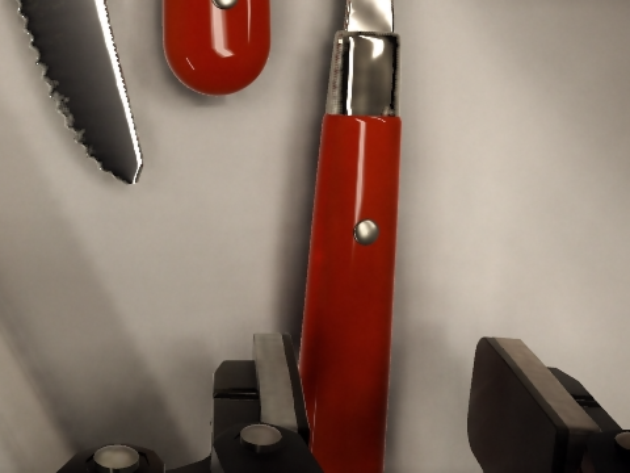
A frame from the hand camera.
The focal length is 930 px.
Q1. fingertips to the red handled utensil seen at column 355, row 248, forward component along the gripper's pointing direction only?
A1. 0.7cm.

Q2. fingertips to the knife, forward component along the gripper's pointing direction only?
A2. 0.8cm.

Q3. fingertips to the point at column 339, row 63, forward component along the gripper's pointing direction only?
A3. 1.2cm.

